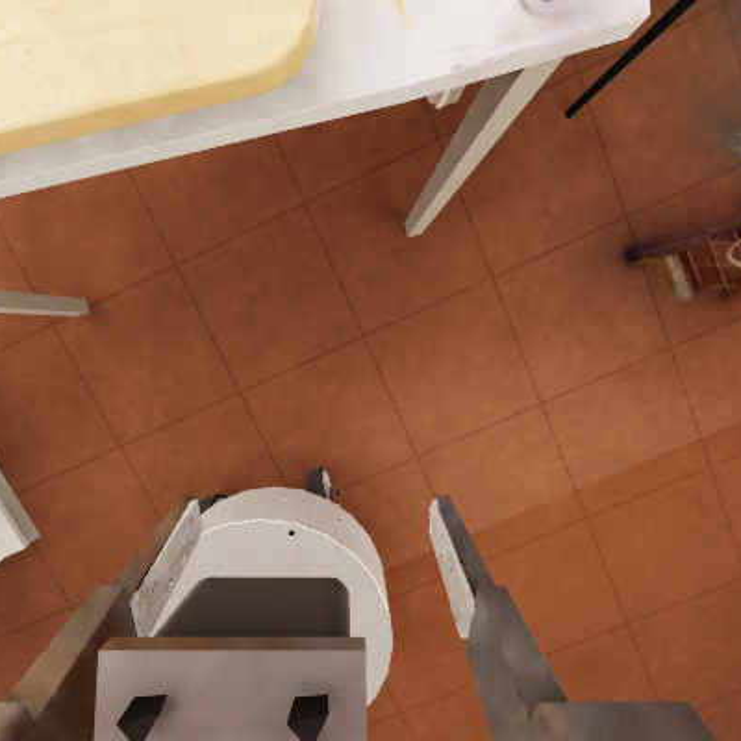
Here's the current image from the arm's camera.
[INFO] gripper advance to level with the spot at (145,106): 0.13 m
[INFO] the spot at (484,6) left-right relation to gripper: right
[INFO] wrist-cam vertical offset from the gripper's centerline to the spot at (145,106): up 0.17 m
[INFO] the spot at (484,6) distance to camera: 0.25 m
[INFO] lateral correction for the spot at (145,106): left 0.10 m
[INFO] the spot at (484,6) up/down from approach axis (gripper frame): up 0.26 m
